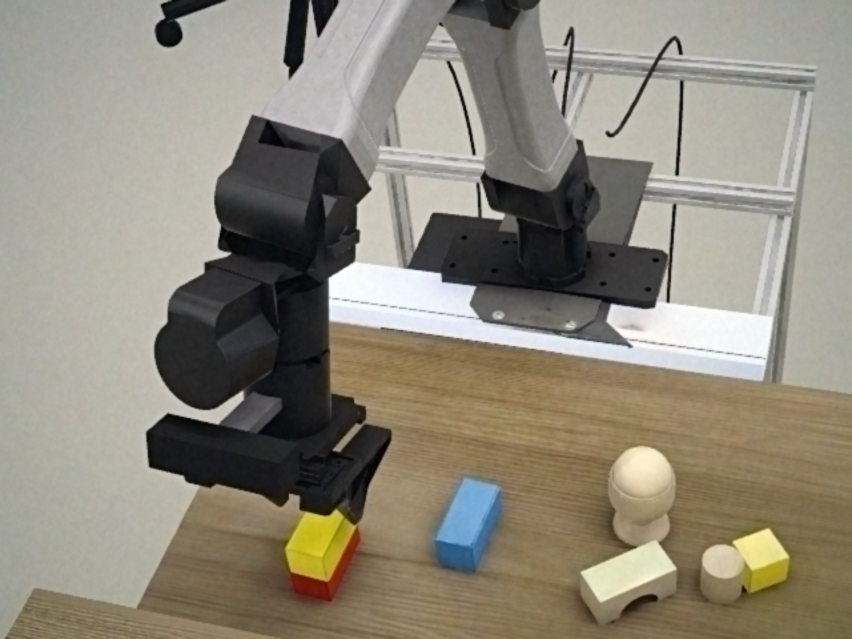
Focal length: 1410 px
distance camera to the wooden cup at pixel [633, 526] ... 104.1cm
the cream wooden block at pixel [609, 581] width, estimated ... 3.2cm
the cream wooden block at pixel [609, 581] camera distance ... 98.6cm
